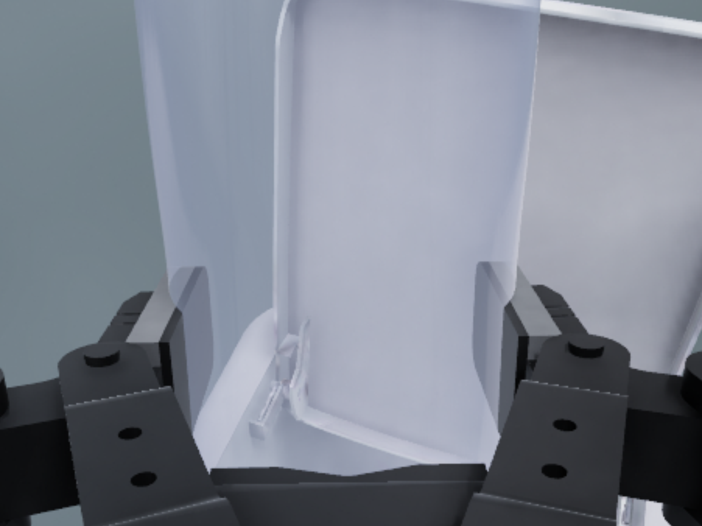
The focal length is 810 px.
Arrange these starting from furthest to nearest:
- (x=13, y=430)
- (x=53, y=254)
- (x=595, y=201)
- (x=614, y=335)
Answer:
(x=53, y=254), (x=614, y=335), (x=595, y=201), (x=13, y=430)

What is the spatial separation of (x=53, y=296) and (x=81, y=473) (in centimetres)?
189.9

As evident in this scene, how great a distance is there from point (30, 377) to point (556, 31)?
64.96 inches

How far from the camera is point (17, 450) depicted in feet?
0.35

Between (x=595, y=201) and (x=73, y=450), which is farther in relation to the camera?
(x=595, y=201)

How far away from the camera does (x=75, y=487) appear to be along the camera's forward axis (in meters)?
0.11

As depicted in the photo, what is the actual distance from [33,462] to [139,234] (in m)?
1.97

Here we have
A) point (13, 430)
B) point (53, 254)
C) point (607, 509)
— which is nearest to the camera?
point (607, 509)

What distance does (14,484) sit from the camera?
0.354 feet

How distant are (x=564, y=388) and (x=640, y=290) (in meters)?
0.21

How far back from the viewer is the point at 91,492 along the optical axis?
0.07 m

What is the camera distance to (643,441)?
0.359 feet

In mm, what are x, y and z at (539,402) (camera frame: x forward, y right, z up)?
(90, 21, -16)

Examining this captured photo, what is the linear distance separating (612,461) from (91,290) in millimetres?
1901

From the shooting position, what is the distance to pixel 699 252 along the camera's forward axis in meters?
0.27

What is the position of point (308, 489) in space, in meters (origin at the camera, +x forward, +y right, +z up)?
(0.085, -0.004, -0.024)

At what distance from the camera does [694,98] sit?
0.807 feet

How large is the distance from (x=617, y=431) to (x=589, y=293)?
21.6 centimetres

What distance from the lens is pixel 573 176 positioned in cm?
27.1

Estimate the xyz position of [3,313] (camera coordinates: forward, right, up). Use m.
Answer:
(1.820, -0.782, -0.114)

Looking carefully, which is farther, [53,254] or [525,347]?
[53,254]

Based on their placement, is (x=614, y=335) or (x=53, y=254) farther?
(x=53, y=254)

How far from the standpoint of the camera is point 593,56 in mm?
248
